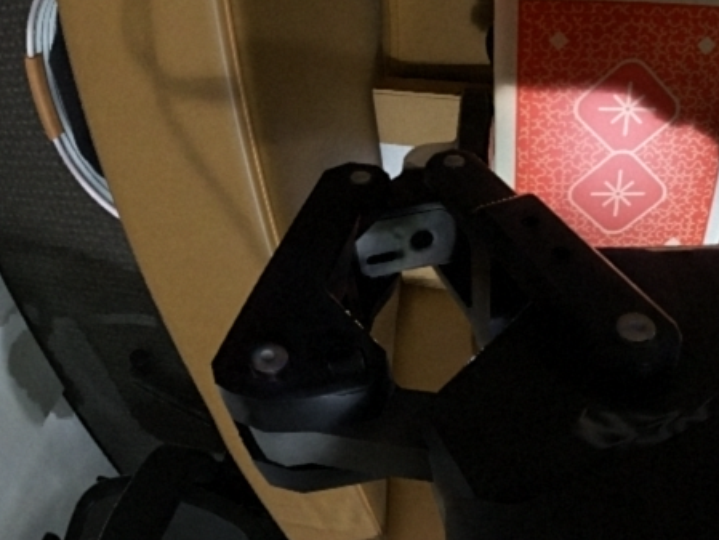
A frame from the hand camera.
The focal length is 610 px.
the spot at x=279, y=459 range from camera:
9.1 centimetres.
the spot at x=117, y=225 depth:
136.5 centimetres.
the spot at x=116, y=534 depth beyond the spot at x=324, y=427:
88.6 centimetres.
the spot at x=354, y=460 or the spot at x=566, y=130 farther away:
The spot at x=566, y=130.
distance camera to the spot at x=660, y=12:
11.6 centimetres.
